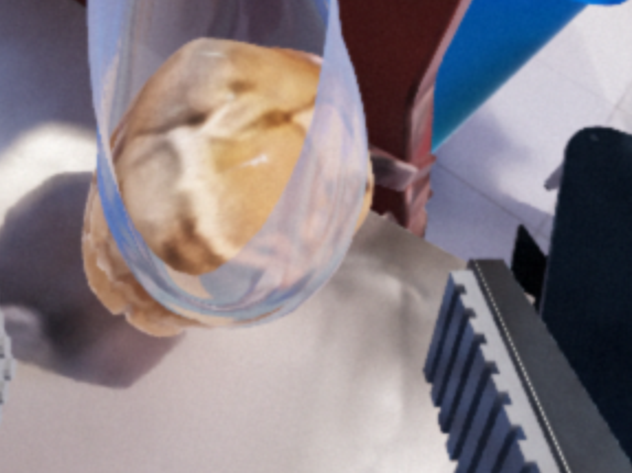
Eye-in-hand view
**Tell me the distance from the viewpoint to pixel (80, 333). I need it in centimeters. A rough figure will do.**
about 31 centimeters

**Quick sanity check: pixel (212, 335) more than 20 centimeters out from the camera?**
yes

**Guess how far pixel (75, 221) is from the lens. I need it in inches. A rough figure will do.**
about 13 inches

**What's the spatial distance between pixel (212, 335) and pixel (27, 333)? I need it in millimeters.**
about 89 millimeters

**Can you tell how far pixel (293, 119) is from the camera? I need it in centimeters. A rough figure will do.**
about 25 centimeters

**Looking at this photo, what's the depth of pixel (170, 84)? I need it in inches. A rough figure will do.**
about 10 inches

